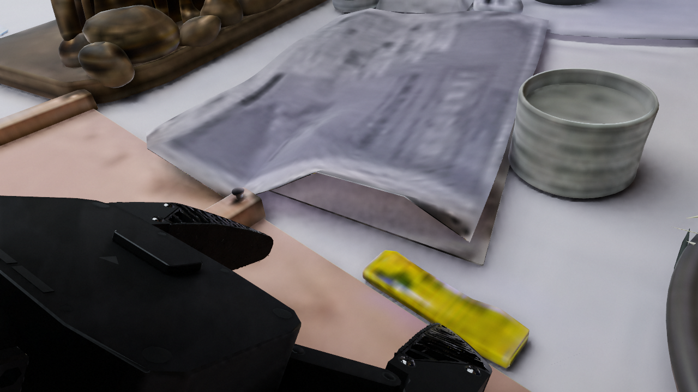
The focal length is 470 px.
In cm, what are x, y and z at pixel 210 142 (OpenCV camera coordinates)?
(-10.8, -4.2, 36.9)

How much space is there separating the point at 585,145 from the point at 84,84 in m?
0.459

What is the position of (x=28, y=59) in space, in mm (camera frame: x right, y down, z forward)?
(-366, -156, 538)

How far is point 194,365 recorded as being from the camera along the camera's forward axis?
75 millimetres

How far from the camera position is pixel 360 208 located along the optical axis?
1.052 ft

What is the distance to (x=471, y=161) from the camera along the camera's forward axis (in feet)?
1.038

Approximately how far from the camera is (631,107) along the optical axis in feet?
1.013

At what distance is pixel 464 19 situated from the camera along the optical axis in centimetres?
55.0

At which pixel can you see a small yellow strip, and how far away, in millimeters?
(455, 307), 243 millimeters

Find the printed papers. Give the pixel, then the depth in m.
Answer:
[323, 116], 0.411 m

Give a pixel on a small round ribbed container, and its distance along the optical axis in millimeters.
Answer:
[594, 149], 286 millimeters

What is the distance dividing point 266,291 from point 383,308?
6.7cm

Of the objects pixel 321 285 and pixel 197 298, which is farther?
pixel 321 285

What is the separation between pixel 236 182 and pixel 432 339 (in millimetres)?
221

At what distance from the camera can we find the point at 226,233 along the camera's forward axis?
212mm

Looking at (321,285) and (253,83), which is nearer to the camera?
(321,285)

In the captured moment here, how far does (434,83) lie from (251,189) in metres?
0.199

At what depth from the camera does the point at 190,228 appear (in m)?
0.192

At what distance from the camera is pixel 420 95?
1.346 ft

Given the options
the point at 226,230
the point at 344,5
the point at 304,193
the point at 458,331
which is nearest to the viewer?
the point at 226,230
